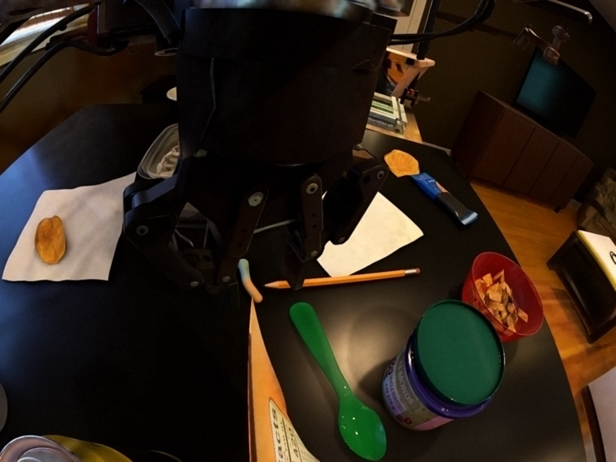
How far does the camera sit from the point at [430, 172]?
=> 20.6 inches
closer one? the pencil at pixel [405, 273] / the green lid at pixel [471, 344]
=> the green lid
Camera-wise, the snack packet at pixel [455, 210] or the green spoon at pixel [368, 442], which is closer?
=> the green spoon
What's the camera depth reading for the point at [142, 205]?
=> 3.9 inches
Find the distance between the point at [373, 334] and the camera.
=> 9.8 inches
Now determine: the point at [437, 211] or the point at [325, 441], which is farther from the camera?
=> the point at [437, 211]
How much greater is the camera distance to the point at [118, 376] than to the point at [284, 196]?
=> 1.6 inches
